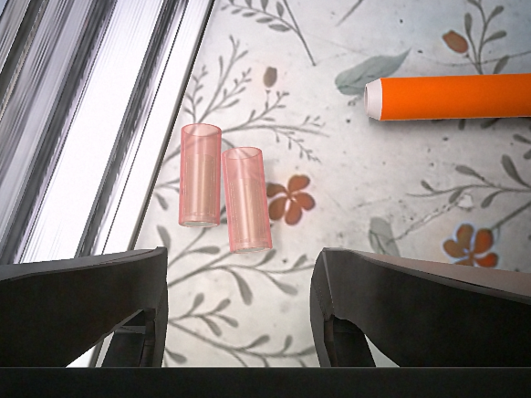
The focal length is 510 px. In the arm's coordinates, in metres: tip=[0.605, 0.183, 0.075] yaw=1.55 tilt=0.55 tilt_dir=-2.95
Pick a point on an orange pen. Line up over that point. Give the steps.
Orange pen: pixel (495, 95)
Where the gripper would land: (269, 296)
Gap right in the image ≈ 0.078 m
Gap up in the image ≈ 0.065 m
Image right, in the arm's axes = (cos(yaw), sin(yaw)) = (cos(1.55), sin(1.55)) = (0.021, 1.000)
Image up, in the arm's axes = (-sin(yaw), cos(yaw)) = (-1.000, 0.021)
Move = gap right * image right + gap up * image up = 0.078 * (0.021, 1.000) + 0.065 * (-1.000, 0.021) = (-0.063, 0.079) m
Goal = tip + move = (0.605, 0.183) + (-0.063, 0.079) = (0.542, 0.262) m
Distance to move = sqrt((-0.063)^2 + 0.079^2) = 0.101 m
Lined up to begin with (within 0.02 m)? 0.101 >= 0.02, so no
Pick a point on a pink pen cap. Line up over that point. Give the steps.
Pink pen cap: pixel (239, 210)
Where the gripper would land: (269, 296)
Gap right in the image ≈ -0.009 m
Gap up in the image ≈ 0.029 m
Image right, in the arm's axes = (cos(yaw), sin(yaw)) = (cos(1.55), sin(1.55)) = (0.021, 1.000)
Image up, in the arm's axes = (-sin(yaw), cos(yaw)) = (-1.000, 0.021)
Move = gap right * image right + gap up * image up = -0.009 * (0.021, 1.000) + 0.029 * (-1.000, 0.021) = (-0.029, -0.008) m
Goal = tip + move = (0.605, 0.183) + (-0.029, -0.008) = (0.576, 0.175) m
Distance to move = sqrt((-0.029)^2 + (-0.008)^2) = 0.030 m
Lined up to begin with (within 0.02 m)? 0.030 >= 0.02, so no
